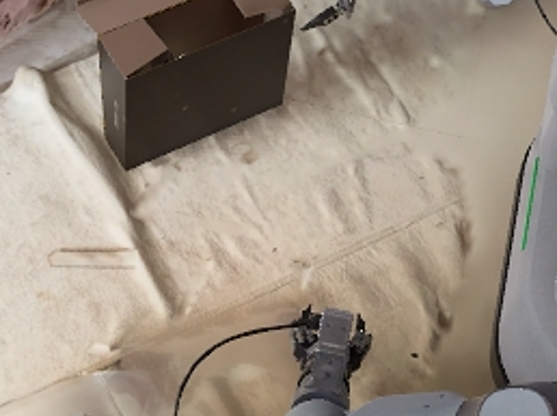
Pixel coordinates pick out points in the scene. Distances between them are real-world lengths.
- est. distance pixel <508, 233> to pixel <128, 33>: 2 ft
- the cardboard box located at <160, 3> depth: 8 ft
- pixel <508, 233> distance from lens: 8 ft
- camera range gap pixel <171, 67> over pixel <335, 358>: 1 ft
